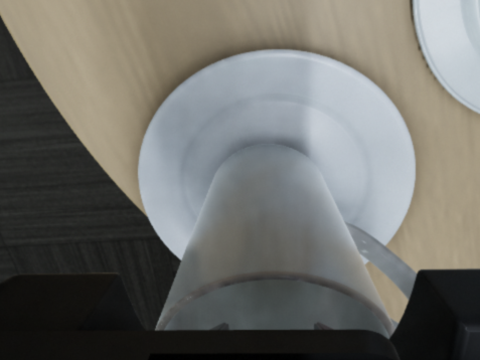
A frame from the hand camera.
Operator: Work out how far left or right the spot at (294, 176) is from the claw.
Robot: 1.2 cm right.
Operator: Say how the jaws should travel, in their own frame, to arrive at the spot at (120, 49).
(a) 9.4 cm right, then 12.0 cm up, then 9.1 cm forward
(b) 9.4 cm right, then 12.0 cm down, then 9.1 cm forward
(c) 9.4 cm left, then 12.0 cm down, then 9.1 cm forward
(d) 9.4 cm left, then 12.0 cm up, then 9.1 cm forward
Robot: d
Operator: Along the approach axis only, how far from the fingertips to the spot at (294, 176)?
(a) 2.0 cm
(b) 3.9 cm
Robot: b
